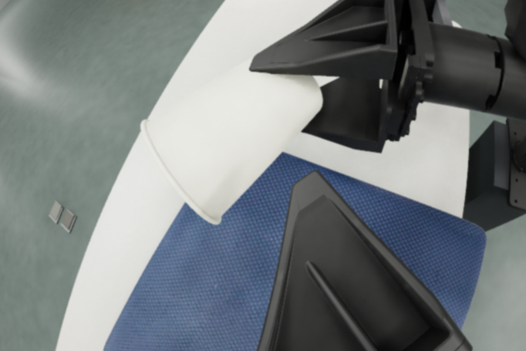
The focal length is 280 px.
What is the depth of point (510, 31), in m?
0.11
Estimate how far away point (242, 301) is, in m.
0.30
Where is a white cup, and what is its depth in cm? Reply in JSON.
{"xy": [221, 136], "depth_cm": 13.8}
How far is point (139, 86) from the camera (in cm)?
167.4
